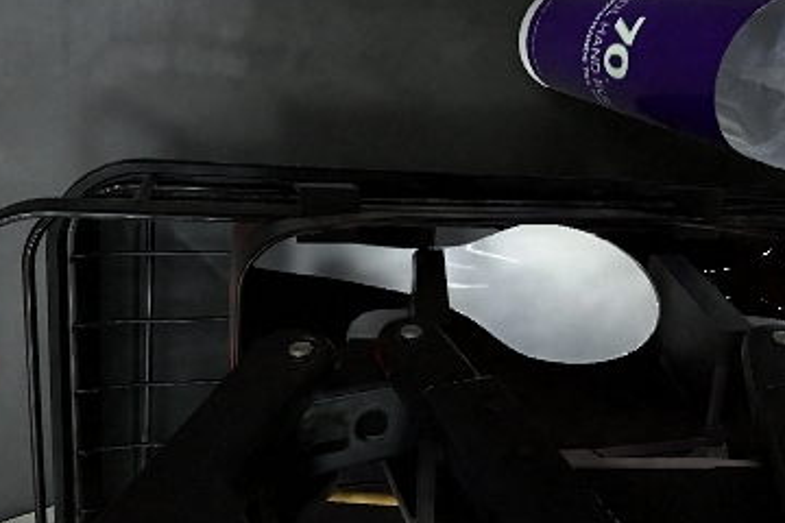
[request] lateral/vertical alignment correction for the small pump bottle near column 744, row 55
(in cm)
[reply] Go 5.5 centimetres right and 5.1 centimetres up.
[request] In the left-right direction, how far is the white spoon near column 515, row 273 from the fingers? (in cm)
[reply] Just about 0.4 centimetres left.
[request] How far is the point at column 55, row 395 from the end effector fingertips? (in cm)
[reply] That's about 18.6 centimetres.
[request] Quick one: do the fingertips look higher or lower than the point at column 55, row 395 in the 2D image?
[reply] In the 2D image, the fingertips appear higher than the point at column 55, row 395.
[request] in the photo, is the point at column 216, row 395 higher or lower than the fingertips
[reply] In the photo, the point at column 216, row 395 appears lower than the fingertips.
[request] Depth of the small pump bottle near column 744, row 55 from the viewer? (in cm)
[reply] The depth is 17.8 centimetres.
